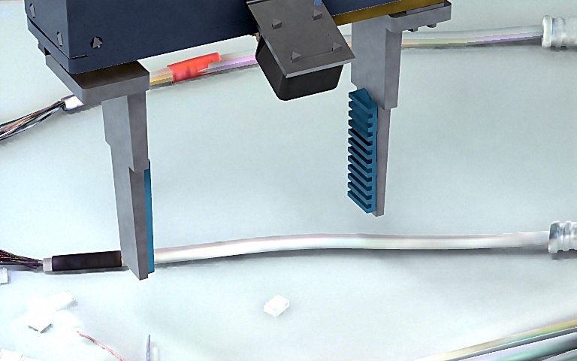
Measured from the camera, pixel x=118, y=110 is 81.8 cm away.
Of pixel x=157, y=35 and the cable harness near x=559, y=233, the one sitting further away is the cable harness near x=559, y=233.
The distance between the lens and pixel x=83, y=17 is 77.3 cm.
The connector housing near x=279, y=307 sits 91.8 cm from the camera.
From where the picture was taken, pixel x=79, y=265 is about 93.6 cm away.
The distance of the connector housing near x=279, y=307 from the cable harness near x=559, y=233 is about 12.0 cm.
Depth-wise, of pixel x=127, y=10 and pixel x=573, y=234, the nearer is pixel x=127, y=10.
